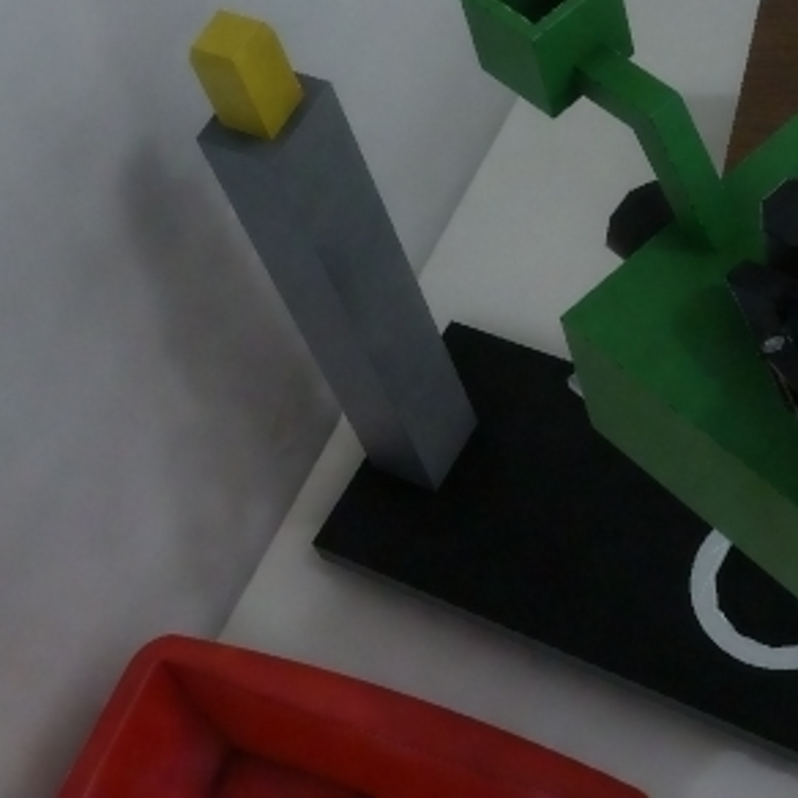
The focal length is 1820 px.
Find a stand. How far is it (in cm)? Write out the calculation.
Position in the image: (438, 490)
Endpoints: (361, 576), (553, 355)
Apparent span = sqrt((553 - 361)**2 + (576 - 355)**2) = 293 px
True span ~ 10.9 cm
Depth = focal length * true span / apparent span = 1820 * 10.9 / 293 = 67.7 cm
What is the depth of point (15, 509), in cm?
53.6
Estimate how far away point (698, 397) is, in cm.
42.1
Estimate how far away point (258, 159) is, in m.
0.51
